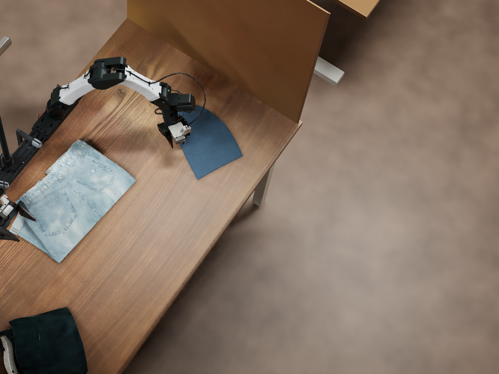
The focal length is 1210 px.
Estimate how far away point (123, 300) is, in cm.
434.5
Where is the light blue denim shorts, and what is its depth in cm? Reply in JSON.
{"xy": [77, 206], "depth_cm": 445.0}
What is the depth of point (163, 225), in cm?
447.6
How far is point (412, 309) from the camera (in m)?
5.224
